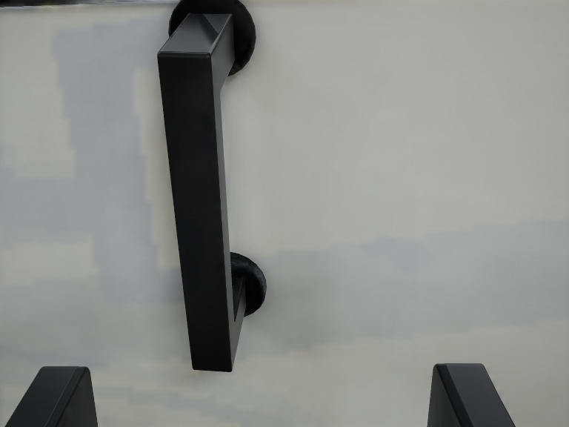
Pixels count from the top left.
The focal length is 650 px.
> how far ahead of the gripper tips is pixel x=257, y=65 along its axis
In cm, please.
approx. 7.2 cm
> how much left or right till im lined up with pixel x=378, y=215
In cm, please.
right: 2.9 cm
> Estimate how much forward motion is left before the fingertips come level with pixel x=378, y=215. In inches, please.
approx. 3.1 in
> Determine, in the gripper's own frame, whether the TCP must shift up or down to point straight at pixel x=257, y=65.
up
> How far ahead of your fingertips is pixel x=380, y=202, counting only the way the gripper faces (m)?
approx. 0.077 m
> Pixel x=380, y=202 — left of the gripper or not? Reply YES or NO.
NO
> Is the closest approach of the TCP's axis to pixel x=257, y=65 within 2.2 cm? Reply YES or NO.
NO
